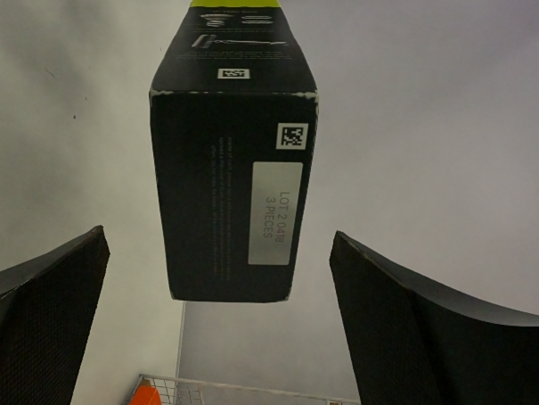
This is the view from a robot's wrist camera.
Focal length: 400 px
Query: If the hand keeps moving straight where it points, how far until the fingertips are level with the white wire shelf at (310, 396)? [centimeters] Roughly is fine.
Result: around 3 centimeters
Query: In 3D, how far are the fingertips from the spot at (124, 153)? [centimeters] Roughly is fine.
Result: around 38 centimeters
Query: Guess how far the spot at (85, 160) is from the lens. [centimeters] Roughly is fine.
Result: around 42 centimeters
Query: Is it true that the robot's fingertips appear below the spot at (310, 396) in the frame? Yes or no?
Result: no
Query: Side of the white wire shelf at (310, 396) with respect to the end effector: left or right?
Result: right
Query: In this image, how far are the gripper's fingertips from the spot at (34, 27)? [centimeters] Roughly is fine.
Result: around 31 centimeters
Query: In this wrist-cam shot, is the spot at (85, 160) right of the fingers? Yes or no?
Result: no
